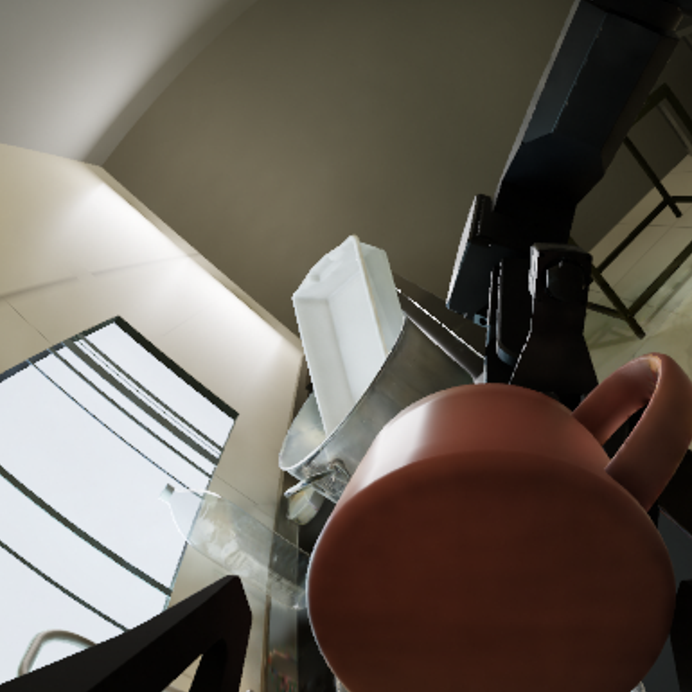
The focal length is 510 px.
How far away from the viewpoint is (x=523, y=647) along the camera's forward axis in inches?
3.12

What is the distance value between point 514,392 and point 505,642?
2.57 inches

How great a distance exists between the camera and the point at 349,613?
0.087 meters

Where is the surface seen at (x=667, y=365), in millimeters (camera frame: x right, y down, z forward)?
(68, 2, 93)

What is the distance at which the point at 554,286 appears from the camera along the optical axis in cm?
20.5

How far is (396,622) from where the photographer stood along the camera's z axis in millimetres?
85

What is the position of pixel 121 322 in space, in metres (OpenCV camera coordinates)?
(-0.687, -0.092, 1.463)

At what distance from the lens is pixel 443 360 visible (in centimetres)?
84.6

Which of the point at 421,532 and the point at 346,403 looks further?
the point at 346,403

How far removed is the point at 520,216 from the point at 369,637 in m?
0.487

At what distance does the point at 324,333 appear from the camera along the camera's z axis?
1.075 metres

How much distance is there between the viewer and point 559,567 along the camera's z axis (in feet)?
0.249

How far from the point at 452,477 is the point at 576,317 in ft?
0.546

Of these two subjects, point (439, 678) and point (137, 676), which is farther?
point (439, 678)

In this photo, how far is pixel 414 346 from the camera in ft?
2.641

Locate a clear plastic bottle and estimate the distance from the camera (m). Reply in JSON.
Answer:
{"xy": [205, 511], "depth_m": 0.792}

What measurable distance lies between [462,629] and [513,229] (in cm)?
43.0

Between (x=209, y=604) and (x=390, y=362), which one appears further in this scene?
(x=390, y=362)
